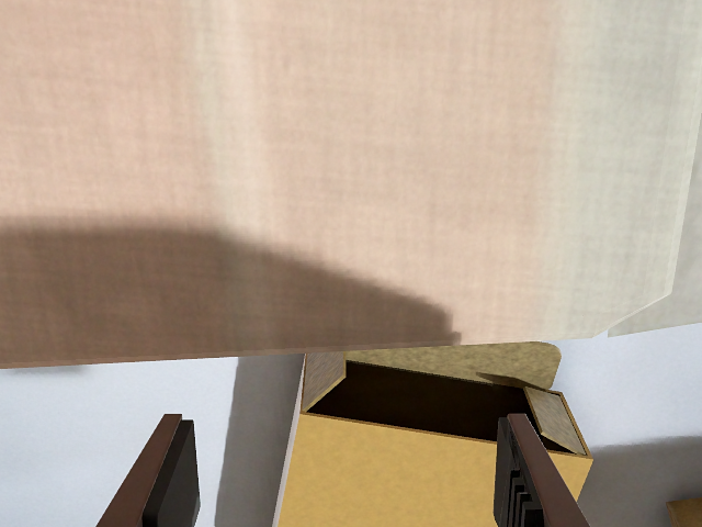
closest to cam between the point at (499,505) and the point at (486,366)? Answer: The point at (499,505).
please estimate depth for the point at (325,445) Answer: Approximately 245 millimeters.
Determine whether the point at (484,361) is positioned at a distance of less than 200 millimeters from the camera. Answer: Nope.
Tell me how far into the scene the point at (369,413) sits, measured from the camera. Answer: Approximately 286 millimeters.
